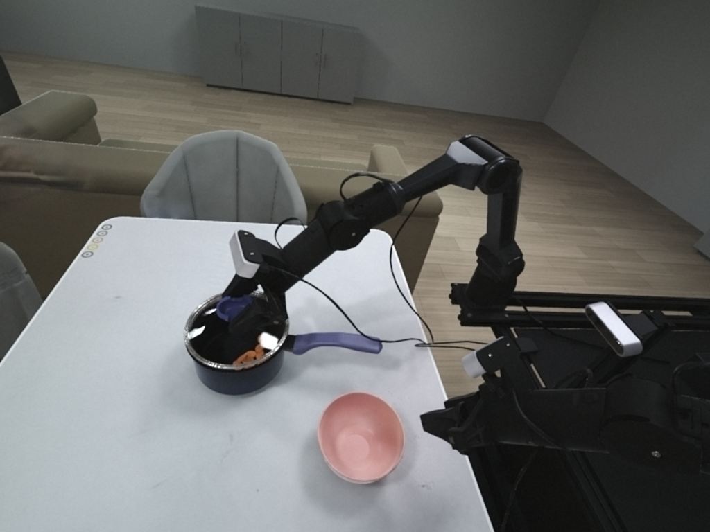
- distance to the pink bowl at 369,444 minus distance to point 505,339 (centimeters): 14.3
- distance camera to point 443,276 (centimeters): 213.9
- point 650,357 distance to camera (centimeters): 84.9
- point 467,269 distance from viewpoint (centimeters): 223.5
